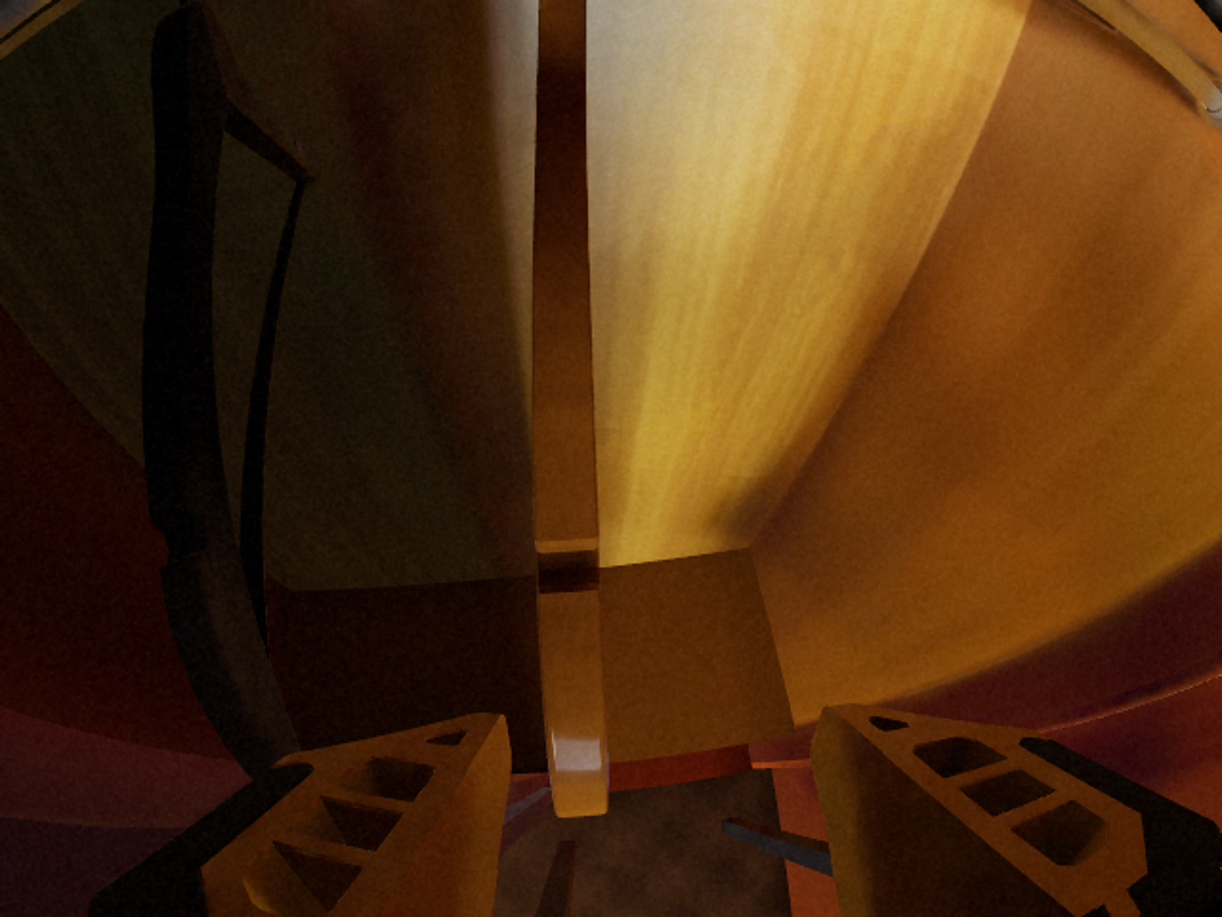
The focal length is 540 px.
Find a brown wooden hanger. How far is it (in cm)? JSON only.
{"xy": [566, 107], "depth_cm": 13.1}
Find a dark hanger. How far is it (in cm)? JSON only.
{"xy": [207, 608], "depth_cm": 9.9}
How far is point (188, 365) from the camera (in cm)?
11.4
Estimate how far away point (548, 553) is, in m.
0.12
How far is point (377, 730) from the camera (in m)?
1.01
